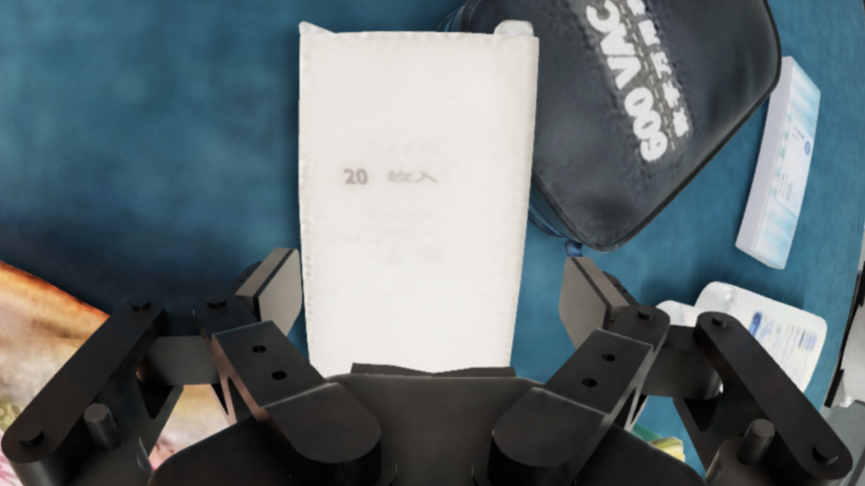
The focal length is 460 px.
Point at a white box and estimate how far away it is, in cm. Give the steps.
Pixel: (370, 168)
Edge pixels: (299, 198), (528, 198)
Size in the image = 528 - 299 = 229 px
Actual size ≈ 7.5 cm
Depth = focal length * actual size / size in the image = 460 * 7.5 / 229 = 15.1 cm
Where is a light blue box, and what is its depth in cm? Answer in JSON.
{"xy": [781, 175], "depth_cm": 24.6}
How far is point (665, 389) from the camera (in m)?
0.091
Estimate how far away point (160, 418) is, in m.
0.081
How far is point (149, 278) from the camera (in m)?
0.169
